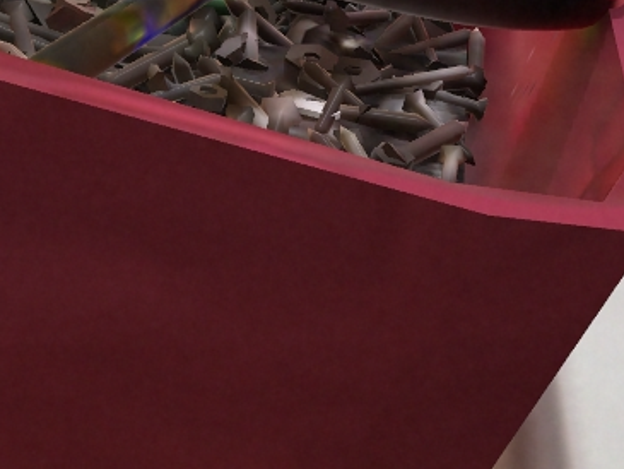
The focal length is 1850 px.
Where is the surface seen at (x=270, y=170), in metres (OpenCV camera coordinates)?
(-0.005, -0.007, 0.208)

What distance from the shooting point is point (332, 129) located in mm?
304

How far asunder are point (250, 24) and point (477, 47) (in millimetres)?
44

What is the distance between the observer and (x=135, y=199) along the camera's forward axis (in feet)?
0.700

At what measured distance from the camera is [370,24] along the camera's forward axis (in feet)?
1.117

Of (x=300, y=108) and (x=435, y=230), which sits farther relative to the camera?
(x=300, y=108)

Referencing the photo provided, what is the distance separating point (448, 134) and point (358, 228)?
9.6 cm

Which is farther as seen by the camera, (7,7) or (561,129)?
(7,7)

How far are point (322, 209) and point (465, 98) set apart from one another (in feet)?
0.383

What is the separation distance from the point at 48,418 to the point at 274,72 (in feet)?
0.322

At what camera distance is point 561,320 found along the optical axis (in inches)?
8.68

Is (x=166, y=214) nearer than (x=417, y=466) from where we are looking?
Yes

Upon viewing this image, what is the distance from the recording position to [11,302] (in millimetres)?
226

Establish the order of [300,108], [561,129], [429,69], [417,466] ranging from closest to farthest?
[417,466] → [561,129] → [300,108] → [429,69]

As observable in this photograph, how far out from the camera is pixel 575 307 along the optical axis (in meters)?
0.219

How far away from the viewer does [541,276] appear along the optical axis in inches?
8.46

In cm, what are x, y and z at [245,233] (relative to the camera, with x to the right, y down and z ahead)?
(-0.8, 0.0, 21.4)

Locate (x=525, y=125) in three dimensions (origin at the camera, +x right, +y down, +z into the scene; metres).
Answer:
(0.033, -0.017, 0.288)

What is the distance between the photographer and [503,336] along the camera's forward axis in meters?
0.221

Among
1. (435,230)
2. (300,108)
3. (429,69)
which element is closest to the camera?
(435,230)

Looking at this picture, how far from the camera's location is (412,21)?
34.2 centimetres
